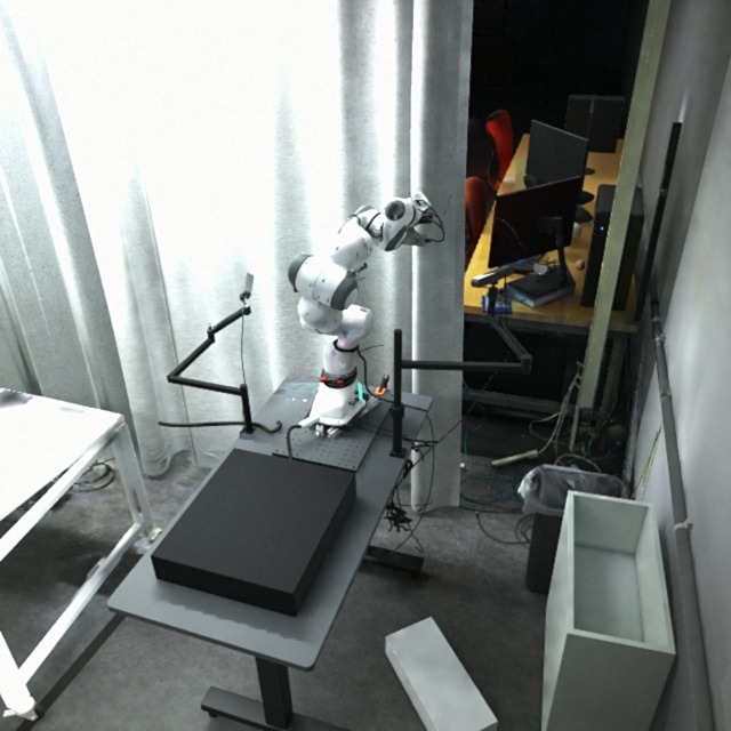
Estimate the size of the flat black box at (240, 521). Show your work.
True size: about 43.5 cm
Endpoints: (187, 507), (330, 547)
Apparent size = sqrt((330 - 187)^2 + (547 - 507)^2) = 148 px
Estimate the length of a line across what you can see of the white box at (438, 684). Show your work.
True size: about 22.5 cm
Endpoints: (412, 701), (464, 668)
Apparent size = sqrt((464 - 412)^2 + (701 - 668)^2) = 62 px
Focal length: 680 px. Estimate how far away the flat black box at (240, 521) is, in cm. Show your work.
Depth = focal length * true size / apparent size = 680 * 43.5 / 148 = 199.9 cm
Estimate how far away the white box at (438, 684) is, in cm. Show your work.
Depth = focal length * true size / apparent size = 680 * 22.5 / 62 = 246.8 cm
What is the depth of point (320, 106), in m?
2.48
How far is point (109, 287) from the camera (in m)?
3.02
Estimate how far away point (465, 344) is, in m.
3.71
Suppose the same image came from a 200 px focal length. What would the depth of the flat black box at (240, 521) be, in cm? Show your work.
Depth = focal length * true size / apparent size = 200 * 43.5 / 148 = 58.8 cm
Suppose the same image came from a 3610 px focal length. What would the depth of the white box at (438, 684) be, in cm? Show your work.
Depth = focal length * true size / apparent size = 3610 * 22.5 / 62 = 1310.1 cm
